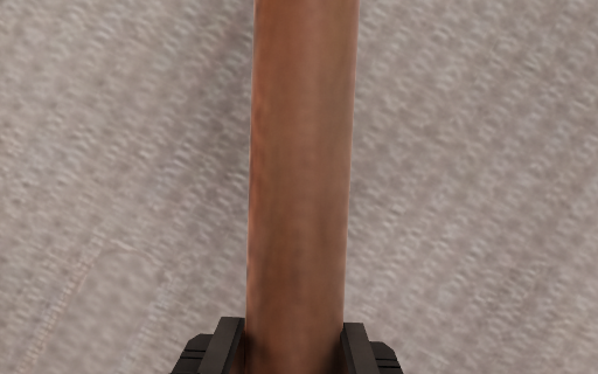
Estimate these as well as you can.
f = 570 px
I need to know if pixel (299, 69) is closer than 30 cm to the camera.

yes

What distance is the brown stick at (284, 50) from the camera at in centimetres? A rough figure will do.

13 cm

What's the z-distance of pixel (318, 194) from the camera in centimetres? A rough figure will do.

13 cm

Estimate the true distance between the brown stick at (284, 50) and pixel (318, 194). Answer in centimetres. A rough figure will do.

3 cm

